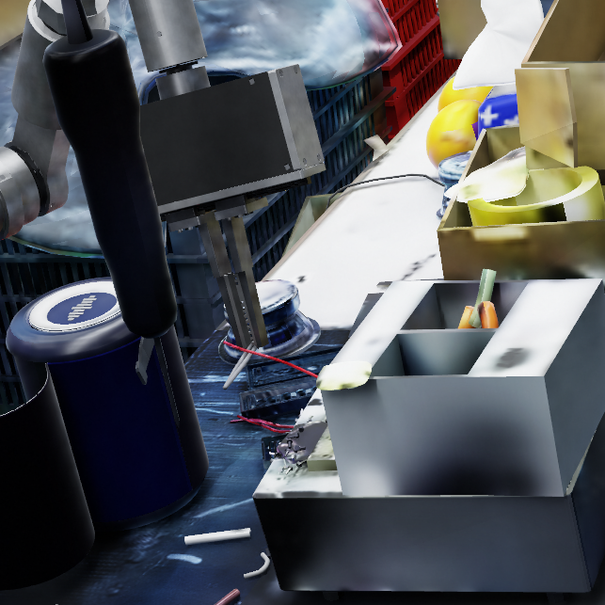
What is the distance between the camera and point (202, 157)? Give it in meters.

1.68 meters

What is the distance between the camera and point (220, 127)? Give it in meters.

1.67 meters

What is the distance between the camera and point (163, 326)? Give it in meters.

1.55 meters

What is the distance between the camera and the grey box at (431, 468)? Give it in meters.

1.44 meters

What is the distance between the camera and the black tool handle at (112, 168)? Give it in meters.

1.50 meters

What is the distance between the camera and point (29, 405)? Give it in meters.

1.56 meters

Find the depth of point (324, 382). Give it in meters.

1.44 meters

